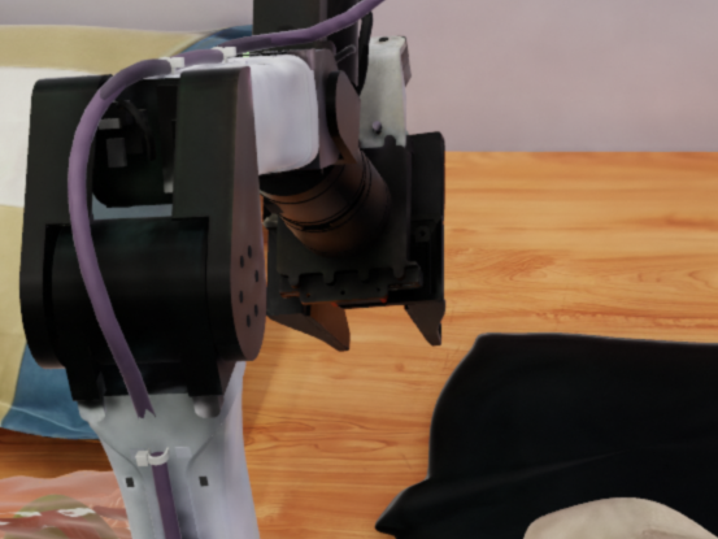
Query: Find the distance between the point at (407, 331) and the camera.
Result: 6.2 feet
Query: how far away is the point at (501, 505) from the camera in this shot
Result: 5.6 feet
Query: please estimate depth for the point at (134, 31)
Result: 6.6 feet
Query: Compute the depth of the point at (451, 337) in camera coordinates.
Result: 6.2 feet
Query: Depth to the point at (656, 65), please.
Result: 6.6 feet
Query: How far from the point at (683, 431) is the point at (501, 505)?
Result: 0.4 feet
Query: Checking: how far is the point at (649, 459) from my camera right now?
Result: 5.7 feet
